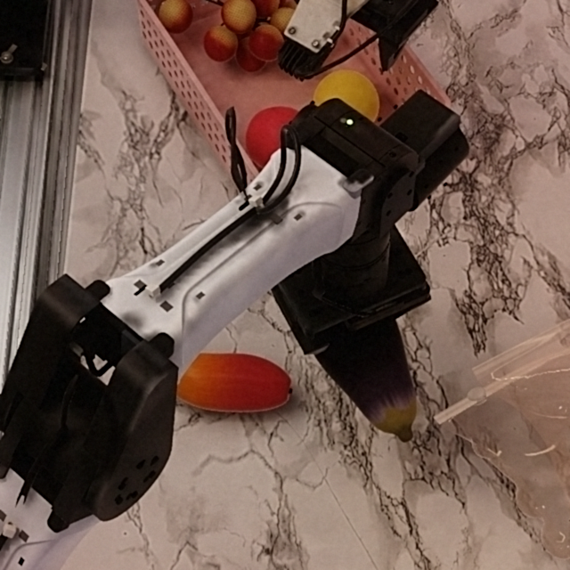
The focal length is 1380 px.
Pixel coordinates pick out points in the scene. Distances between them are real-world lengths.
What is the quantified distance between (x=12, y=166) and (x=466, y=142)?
20.93 inches

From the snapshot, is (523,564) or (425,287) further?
(523,564)

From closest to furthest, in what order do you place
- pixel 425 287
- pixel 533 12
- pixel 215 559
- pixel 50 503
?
1. pixel 50 503
2. pixel 425 287
3. pixel 215 559
4. pixel 533 12

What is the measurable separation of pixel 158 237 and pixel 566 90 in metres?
0.460

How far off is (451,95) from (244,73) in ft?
0.706

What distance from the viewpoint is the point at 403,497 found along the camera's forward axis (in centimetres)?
117.7

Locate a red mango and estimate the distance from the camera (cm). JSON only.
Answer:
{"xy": [261, 393], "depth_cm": 118.1}

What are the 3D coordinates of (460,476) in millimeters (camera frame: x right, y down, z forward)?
(151, 166, 1190)

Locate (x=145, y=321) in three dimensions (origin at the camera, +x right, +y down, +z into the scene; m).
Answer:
(-0.079, 0.021, 0.784)

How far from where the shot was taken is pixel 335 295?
1.025 m

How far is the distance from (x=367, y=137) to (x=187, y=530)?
421 millimetres

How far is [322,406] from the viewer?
1220mm

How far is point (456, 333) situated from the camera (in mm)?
1268

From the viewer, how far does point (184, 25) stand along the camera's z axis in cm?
139.4

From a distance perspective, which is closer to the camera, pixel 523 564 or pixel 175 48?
pixel 523 564

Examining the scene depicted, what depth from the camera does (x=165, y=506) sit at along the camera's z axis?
3.812 feet

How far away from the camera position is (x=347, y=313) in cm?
103.3

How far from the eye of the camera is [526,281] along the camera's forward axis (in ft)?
4.273
